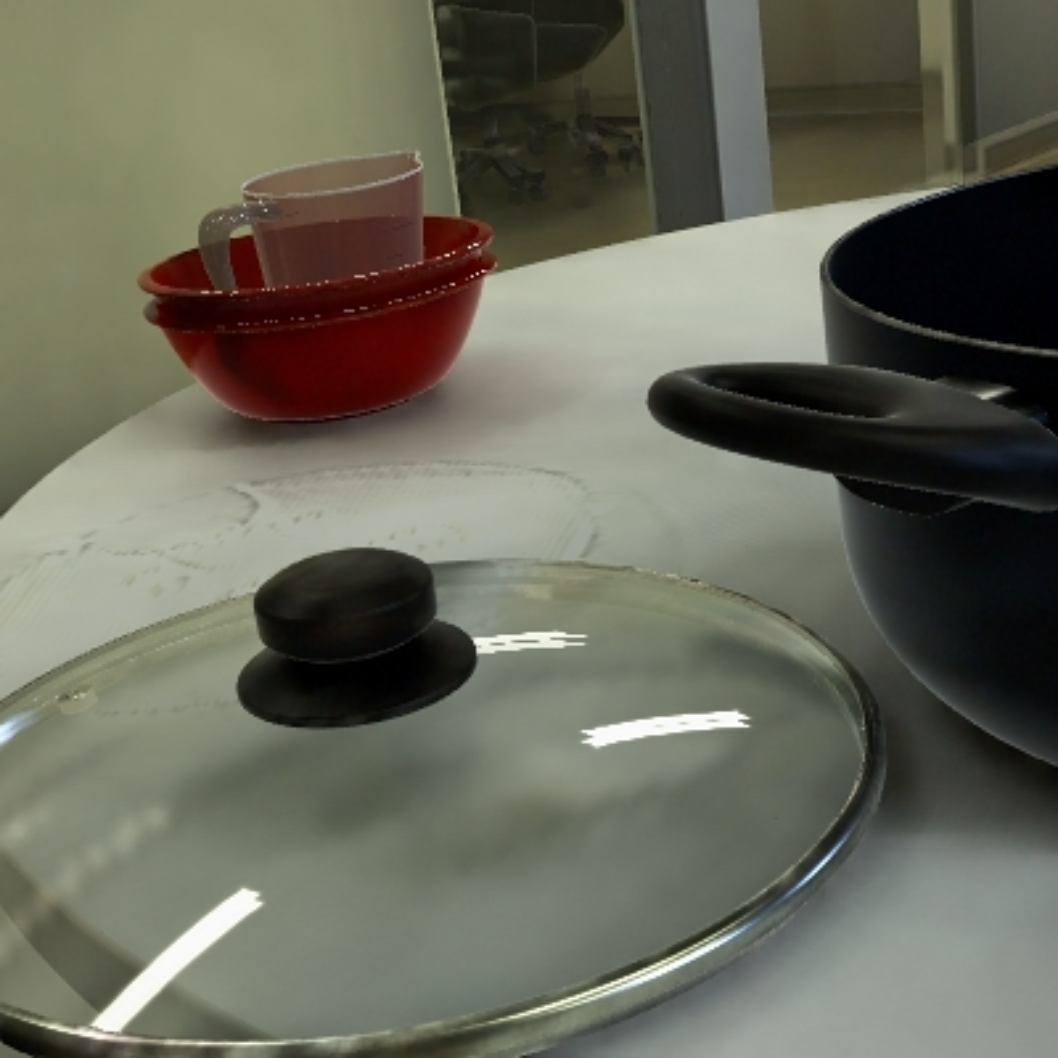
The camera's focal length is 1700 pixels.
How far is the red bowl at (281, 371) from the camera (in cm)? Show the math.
True span ≈ 12.7 cm
Opposite edges: (188, 368), (470, 325)
Span in pixels = √((470 − 188)² + (368 − 325)²) = 285 px
Depth = focal length × true span ÷ span in pixels = 1700 × 12.7 ÷ 285 = 75.8 cm
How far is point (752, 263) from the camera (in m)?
0.933
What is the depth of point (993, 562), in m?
0.357
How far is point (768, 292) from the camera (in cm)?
86.4
